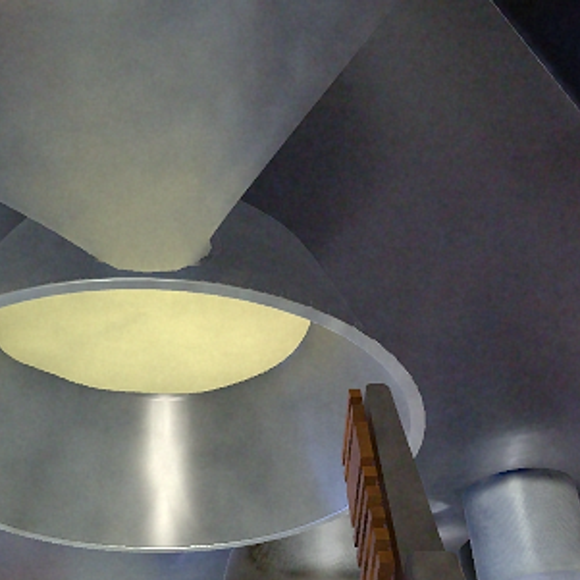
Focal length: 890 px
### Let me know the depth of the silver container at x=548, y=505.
Approx. 45.6 cm

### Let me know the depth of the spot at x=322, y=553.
Approx. 47.9 cm

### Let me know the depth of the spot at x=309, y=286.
Approx. 25.8 cm

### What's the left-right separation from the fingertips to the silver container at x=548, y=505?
Right by 17.9 cm

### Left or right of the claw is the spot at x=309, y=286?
Right

